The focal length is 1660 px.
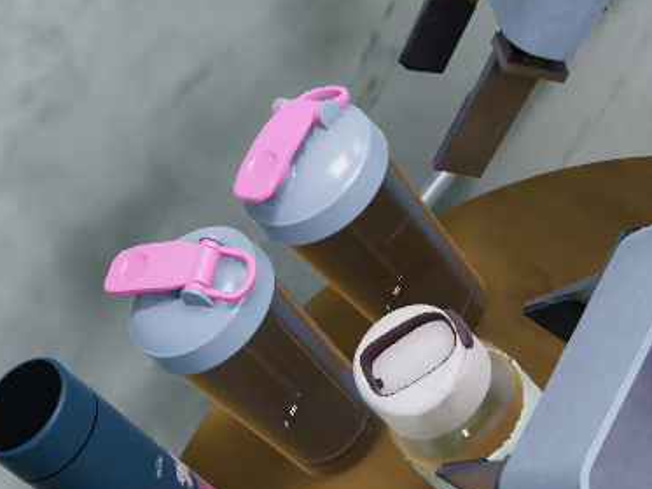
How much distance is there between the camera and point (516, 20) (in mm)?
861

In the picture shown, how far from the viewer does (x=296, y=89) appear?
1425mm

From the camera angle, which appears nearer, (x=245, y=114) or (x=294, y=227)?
(x=294, y=227)

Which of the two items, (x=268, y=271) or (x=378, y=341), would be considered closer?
(x=378, y=341)

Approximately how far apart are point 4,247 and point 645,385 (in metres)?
0.738

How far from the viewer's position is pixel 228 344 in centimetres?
95.5

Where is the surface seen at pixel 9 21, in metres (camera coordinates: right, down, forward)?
(-0.239, -0.168, 1.240)

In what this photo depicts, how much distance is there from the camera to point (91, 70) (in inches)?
51.06

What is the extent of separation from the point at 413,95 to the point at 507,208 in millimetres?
398

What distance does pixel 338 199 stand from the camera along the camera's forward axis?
3.149 feet

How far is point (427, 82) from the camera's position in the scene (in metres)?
1.512

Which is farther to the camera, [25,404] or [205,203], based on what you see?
[205,203]

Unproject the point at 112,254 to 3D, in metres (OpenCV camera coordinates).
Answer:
(-0.177, 0.008, 1.368)

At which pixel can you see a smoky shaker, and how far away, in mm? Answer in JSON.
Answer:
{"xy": [394, 252], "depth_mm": 1007}

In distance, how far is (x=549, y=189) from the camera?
1.118 meters

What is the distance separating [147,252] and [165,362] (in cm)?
6.6

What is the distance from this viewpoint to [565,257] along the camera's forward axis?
107.6 centimetres

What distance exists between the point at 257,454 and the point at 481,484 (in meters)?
0.345
